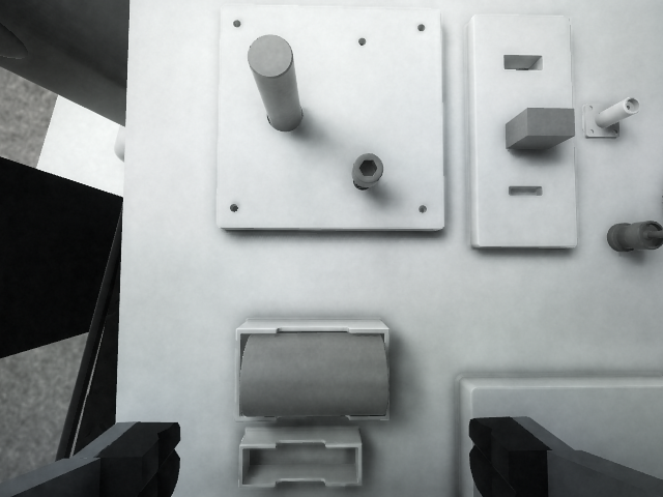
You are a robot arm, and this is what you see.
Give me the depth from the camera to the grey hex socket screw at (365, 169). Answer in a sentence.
I'd estimate 13.1cm.
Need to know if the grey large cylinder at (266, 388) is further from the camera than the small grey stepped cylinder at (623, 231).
no
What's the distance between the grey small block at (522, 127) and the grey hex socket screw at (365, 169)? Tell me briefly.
Roughly 7.3cm in a straight line.
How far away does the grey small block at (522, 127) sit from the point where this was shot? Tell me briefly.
13.5cm.
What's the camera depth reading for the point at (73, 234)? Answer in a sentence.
The point at (73, 234) sits about 26.1cm away.
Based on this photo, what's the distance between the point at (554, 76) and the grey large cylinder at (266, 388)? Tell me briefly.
About 19.7cm.
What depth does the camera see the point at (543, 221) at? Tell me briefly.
Maybe 14.8cm.
